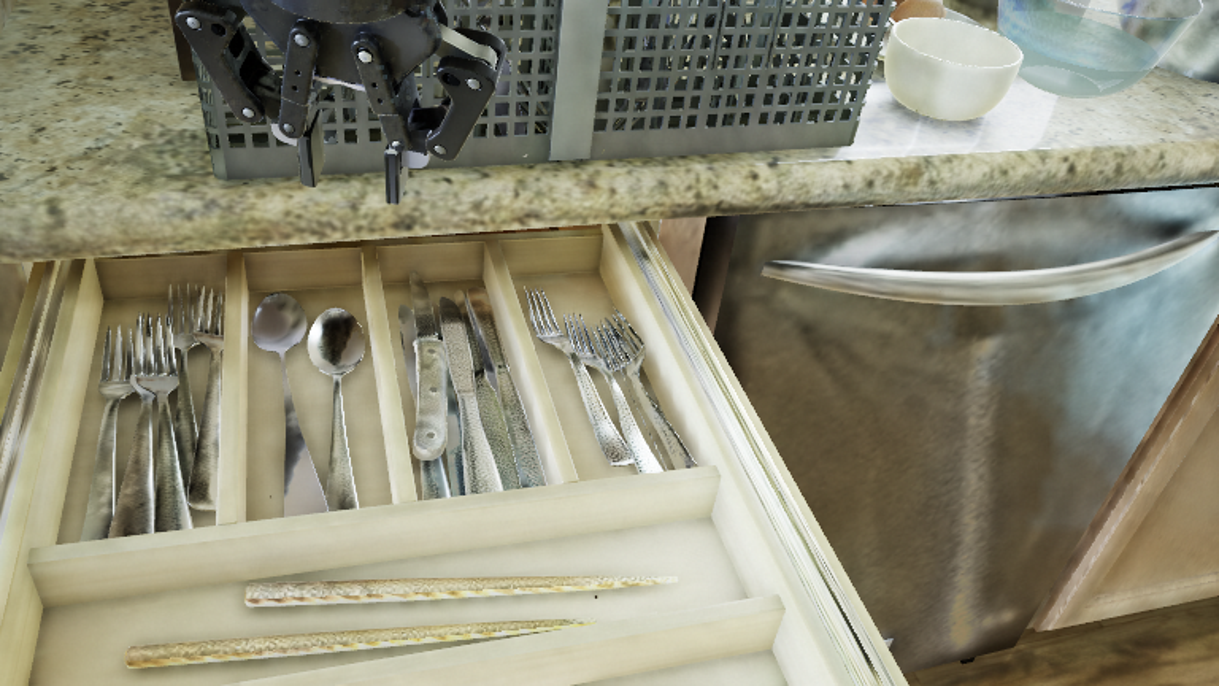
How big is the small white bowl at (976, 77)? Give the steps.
Physical size ≈ 10.2 cm
Edges: (885, 54), (1010, 85)
Apparent size = sqrt((1010 - 885)^2 + (85 - 54)^2) = 129 px
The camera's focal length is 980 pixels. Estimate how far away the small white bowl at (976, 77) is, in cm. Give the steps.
Depth = focal length * physical size / apparent size = 980 * 10.2 / 129 = 77.5 cm
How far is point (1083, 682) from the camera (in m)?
1.49
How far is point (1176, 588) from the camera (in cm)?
142.5
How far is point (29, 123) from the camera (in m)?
0.66
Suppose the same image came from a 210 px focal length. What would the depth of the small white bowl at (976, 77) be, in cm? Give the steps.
Depth = focal length * physical size / apparent size = 210 * 10.2 / 129 = 16.6 cm
